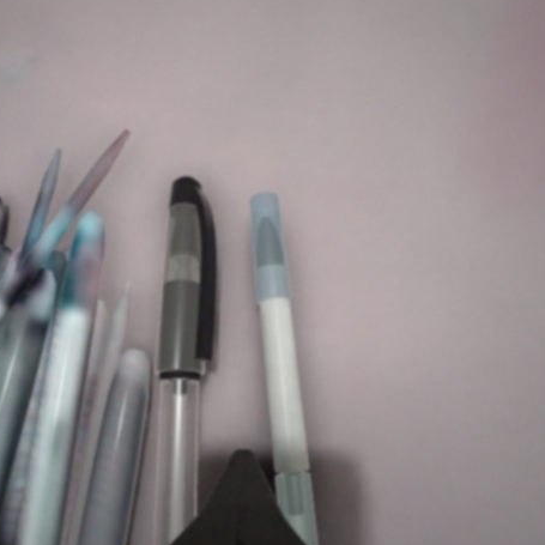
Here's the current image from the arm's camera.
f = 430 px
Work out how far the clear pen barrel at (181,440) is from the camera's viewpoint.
~102 millimetres
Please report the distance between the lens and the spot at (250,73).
~164 millimetres
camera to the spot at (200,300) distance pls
~115 millimetres
